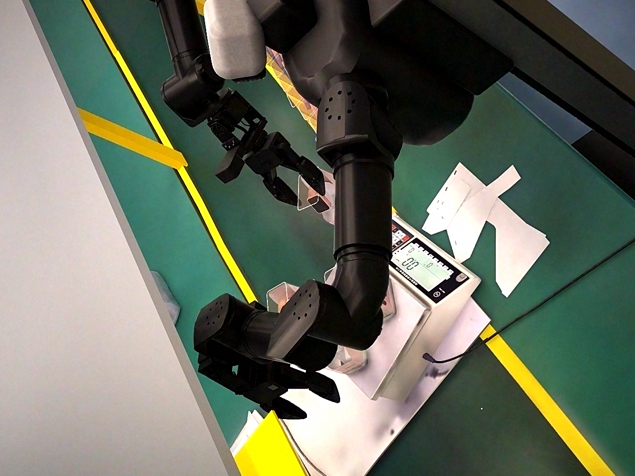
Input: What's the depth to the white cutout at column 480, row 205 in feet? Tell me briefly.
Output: Roughly 6.5 ft.
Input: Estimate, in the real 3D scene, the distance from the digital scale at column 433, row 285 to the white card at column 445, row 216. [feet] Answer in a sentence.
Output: My estimate is 0.6 ft.
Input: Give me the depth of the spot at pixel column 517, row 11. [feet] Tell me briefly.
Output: Estimated at 5.1 ft.
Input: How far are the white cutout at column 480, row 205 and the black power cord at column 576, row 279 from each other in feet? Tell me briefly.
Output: About 1.0 ft, straight-line.
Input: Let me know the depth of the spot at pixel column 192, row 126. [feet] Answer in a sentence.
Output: The camera is 6.3 ft from the spot at pixel column 192, row 126.
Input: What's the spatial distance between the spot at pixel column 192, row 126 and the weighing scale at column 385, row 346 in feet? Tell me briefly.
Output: Close to 1.9 ft.
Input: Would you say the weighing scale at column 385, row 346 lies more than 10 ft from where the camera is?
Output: nope
